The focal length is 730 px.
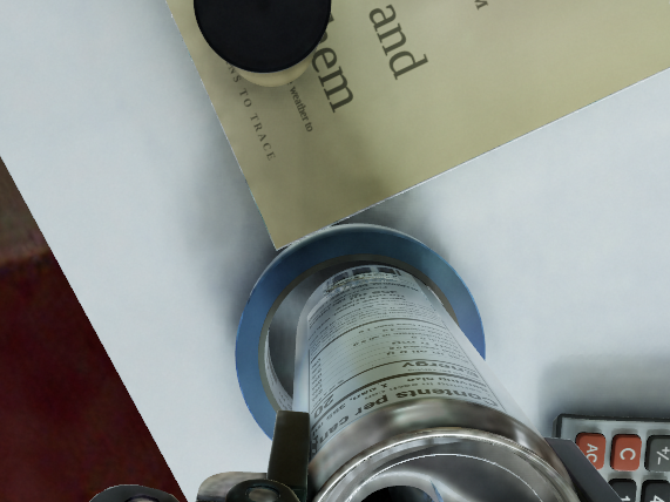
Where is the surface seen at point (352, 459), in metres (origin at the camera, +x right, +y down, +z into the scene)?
(0.003, 0.036, 0.124)

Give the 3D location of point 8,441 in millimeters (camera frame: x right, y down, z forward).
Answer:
(-325, 190, 706)

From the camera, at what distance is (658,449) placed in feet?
0.96

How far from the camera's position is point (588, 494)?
135mm

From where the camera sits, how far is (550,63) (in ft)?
0.82

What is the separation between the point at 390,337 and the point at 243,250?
0.414 ft

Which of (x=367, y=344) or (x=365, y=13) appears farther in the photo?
(x=365, y=13)

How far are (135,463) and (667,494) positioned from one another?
0.55 metres

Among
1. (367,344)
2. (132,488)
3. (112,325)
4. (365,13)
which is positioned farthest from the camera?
(112,325)

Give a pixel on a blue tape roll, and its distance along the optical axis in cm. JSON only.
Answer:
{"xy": [268, 294], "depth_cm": 26.5}

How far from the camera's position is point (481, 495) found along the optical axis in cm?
12.8

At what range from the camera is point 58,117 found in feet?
0.91

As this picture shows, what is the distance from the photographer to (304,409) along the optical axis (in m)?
0.17

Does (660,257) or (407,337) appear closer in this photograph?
(407,337)

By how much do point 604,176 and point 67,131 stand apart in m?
0.21

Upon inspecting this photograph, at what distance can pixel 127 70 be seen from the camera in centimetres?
27.7

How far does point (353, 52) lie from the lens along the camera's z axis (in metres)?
0.25

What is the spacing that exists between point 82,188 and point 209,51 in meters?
0.08

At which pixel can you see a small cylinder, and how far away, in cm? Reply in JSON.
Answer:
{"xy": [271, 31], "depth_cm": 16.7}
